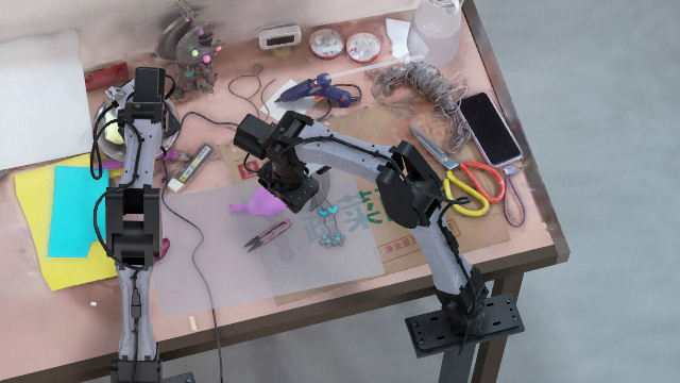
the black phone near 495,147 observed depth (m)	3.6
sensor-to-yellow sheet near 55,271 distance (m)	3.5
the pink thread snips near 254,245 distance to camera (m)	3.5
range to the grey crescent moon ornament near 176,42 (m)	3.5
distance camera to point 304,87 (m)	3.6
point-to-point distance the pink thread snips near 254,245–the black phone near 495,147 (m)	0.5
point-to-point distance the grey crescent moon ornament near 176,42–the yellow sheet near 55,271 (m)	0.5
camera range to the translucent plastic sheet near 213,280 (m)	3.5
